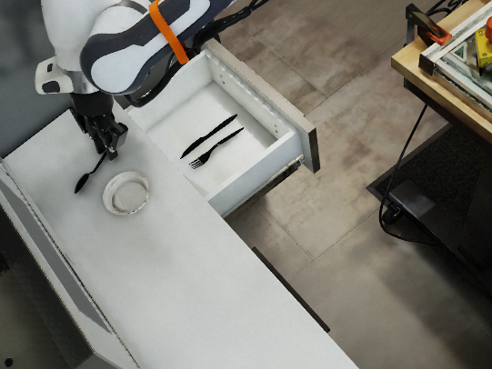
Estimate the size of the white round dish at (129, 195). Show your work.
True size ≈ 8.8 cm
Opposite edges: (103, 193), (149, 193)
Size in the image = 149 - 103 = 46 px
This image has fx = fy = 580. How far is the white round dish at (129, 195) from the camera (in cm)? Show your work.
Depth = focal length * true size / size in the image = 580 * 8.8 / 46 = 111.0 cm
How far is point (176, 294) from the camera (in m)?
1.003
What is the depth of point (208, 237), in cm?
103.3
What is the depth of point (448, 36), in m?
1.173
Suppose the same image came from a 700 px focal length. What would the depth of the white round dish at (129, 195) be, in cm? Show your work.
Depth = focal length * true size / size in the image = 700 * 8.8 / 46 = 133.9 cm
